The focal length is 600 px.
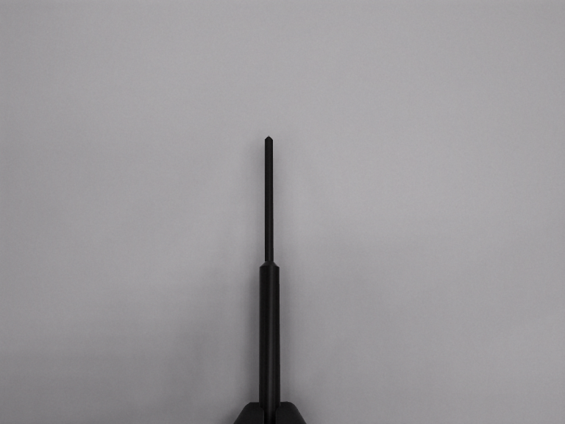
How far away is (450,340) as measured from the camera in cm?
11.9

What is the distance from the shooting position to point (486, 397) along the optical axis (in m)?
0.117

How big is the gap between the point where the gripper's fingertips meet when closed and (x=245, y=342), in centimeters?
1.7

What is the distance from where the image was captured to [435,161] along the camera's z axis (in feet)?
0.403

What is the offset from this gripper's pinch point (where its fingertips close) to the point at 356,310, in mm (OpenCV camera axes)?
(17, -20, 9)

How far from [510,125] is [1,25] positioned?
10.7 cm

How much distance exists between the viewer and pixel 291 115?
12.4 cm

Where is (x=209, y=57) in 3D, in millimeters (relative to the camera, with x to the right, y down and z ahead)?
(-15, -32, 125)

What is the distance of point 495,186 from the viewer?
12.2cm

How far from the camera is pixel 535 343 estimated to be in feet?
0.390

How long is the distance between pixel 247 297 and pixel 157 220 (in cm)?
2.4

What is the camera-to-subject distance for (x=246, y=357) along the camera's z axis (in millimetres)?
118

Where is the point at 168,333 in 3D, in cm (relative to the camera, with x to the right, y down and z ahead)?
(-2.2, 2.4, 11.8)

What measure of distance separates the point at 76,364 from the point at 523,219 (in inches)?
3.66

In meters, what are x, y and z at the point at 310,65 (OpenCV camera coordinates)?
(0.006, -0.030, 0.125)

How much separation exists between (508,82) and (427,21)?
2.1 cm

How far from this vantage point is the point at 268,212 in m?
0.114

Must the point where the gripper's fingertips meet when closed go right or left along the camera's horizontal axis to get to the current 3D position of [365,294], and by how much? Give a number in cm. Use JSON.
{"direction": "right", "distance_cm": 1.9}

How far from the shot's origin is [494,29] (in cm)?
12.6

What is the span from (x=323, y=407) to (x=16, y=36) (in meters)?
0.098

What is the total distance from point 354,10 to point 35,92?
0.068 m
